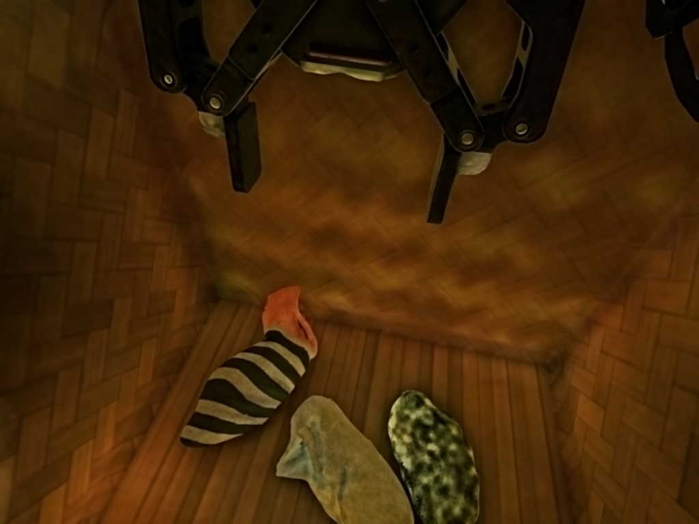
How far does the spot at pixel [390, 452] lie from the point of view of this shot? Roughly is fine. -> 0.27 m.
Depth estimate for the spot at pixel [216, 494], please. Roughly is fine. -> 0.25 m.
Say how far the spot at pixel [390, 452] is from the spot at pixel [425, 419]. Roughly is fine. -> 0.03 m.
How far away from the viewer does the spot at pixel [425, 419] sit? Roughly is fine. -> 0.26 m.
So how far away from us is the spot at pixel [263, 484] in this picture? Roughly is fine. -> 0.25 m.
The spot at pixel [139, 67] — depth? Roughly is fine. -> 0.21 m.
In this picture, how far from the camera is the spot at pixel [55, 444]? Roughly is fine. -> 0.20 m.
